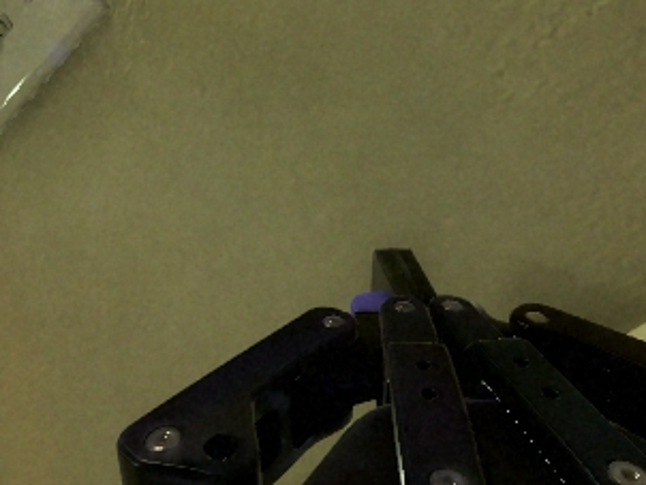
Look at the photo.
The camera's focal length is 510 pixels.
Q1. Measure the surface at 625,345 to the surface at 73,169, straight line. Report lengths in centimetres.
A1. 25.7

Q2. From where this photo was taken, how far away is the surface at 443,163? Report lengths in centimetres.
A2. 20.4

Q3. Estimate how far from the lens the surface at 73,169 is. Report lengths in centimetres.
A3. 26.6

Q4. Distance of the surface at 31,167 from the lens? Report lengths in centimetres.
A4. 27.6

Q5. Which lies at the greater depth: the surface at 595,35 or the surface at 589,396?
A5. surface at 595,35

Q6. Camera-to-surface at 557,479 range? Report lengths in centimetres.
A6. 8.1

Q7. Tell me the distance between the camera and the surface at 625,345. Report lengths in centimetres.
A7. 11.2

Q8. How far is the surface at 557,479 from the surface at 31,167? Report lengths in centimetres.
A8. 28.7

